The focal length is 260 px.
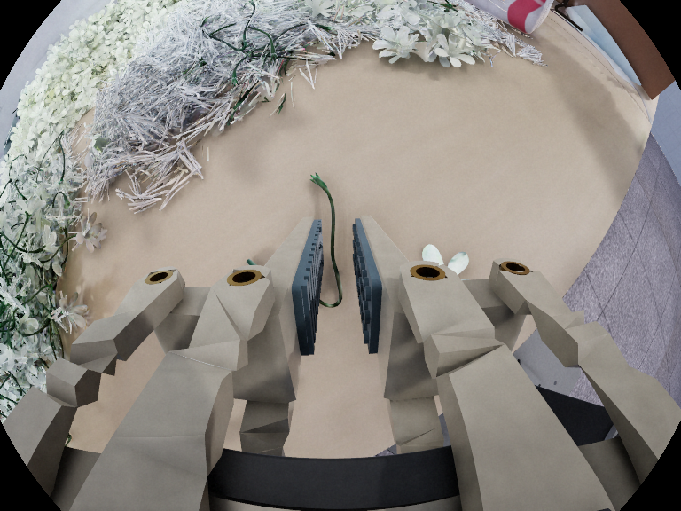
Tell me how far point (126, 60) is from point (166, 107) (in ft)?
0.75

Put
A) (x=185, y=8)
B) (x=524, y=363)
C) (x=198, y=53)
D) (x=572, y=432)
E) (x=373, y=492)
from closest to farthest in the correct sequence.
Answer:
(x=373, y=492), (x=198, y=53), (x=185, y=8), (x=572, y=432), (x=524, y=363)

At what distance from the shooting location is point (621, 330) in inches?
29.41

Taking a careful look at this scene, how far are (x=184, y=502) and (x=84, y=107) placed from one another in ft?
1.31

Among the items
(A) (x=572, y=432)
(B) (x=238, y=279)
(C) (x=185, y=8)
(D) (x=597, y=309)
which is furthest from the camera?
(D) (x=597, y=309)

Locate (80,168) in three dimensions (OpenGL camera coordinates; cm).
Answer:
(-24.3, 8.2, -14.6)

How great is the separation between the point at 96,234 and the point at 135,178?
0.06 metres

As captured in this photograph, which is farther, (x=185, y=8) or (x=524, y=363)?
(x=524, y=363)

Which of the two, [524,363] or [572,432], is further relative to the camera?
[524,363]

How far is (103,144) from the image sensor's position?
12.7 centimetres

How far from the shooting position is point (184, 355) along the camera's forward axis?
0.02 meters

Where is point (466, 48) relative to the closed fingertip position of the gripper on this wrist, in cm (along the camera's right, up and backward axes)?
(9.3, 14.5, -2.9)

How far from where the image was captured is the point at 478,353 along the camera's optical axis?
0.94 inches

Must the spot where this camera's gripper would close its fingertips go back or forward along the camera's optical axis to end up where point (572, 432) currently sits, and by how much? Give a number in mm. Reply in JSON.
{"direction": "forward", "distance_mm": 86}

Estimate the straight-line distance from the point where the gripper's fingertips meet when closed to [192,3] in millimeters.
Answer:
312

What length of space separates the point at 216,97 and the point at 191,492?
0.668ft

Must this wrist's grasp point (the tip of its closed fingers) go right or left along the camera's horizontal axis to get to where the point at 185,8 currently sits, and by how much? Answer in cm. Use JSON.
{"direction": "left", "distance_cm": 16.1}

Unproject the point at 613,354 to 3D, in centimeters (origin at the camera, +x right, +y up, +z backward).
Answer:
(3.5, -1.3, -1.8)

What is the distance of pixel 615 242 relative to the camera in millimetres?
847

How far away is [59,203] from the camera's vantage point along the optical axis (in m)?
0.13

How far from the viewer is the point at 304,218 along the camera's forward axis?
0.321 feet

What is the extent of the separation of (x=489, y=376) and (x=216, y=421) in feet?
0.08

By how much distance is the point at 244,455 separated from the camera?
0.02m

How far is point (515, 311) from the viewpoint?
0.03 metres

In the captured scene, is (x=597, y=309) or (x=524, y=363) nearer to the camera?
(x=524, y=363)

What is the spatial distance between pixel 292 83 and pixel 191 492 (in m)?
0.19

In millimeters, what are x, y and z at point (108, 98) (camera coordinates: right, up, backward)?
(-173, 118, -113)
